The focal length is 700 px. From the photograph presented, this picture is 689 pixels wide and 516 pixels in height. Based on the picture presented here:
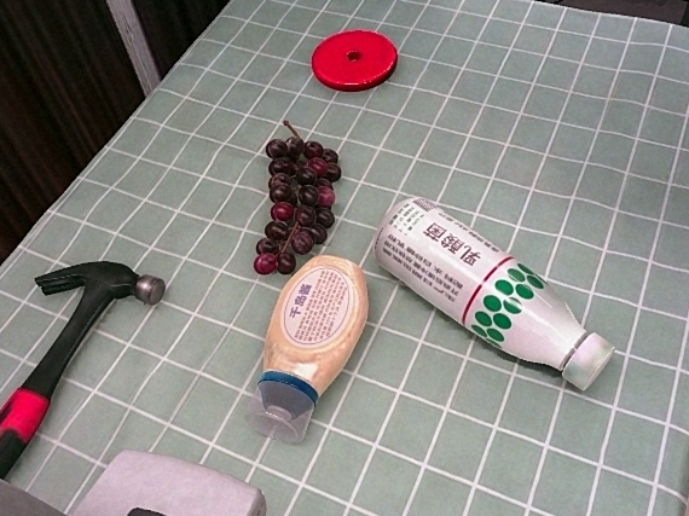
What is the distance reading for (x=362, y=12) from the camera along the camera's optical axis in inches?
33.14

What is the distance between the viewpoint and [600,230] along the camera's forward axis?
623mm

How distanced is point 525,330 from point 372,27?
460 millimetres

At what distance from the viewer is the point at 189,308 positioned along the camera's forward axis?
61.5 cm

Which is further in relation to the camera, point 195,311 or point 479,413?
point 195,311

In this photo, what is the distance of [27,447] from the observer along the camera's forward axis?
550mm

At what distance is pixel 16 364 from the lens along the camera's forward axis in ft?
1.958

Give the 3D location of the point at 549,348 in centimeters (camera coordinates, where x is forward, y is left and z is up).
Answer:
(51.3, -15.0, -6.6)

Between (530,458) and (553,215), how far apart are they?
0.231 metres

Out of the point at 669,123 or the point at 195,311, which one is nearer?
the point at 195,311

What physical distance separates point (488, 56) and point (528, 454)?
45.3 centimetres

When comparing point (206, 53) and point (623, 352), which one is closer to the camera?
point (623, 352)

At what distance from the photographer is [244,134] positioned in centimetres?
73.7

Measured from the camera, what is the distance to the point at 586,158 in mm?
674

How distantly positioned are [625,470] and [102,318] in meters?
0.442

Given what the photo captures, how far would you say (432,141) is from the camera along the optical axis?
70.7cm

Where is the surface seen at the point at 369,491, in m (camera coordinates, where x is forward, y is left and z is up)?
(0.507, -0.018, -0.169)
